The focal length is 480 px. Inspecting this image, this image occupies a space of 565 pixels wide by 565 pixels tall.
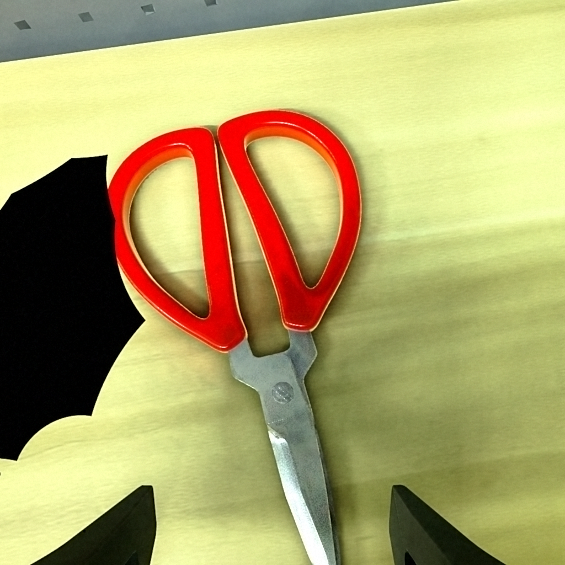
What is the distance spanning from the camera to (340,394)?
15.9cm

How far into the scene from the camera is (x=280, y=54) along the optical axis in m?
0.188

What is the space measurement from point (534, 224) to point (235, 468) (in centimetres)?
13.4

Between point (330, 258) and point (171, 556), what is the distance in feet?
0.351

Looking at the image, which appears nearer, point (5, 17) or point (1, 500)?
point (1, 500)

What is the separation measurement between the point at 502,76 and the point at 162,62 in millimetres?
133

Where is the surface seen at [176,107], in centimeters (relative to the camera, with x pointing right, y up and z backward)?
(-4.1, 6.7, -18.3)

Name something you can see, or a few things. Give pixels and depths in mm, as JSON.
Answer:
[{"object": "red handled scissors", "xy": [197, 143], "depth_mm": 168}]

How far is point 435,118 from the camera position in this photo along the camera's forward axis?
181 mm

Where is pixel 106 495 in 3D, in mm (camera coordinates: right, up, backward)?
(-56, -68, -152)

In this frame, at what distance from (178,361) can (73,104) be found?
4.27 inches

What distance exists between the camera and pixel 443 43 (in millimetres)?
188

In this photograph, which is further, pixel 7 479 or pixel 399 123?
pixel 399 123

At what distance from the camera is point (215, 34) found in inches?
7.50

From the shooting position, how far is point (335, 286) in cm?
15.7

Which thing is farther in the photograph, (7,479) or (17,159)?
(17,159)

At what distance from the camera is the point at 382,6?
0.198 meters

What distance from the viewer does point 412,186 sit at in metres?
0.175
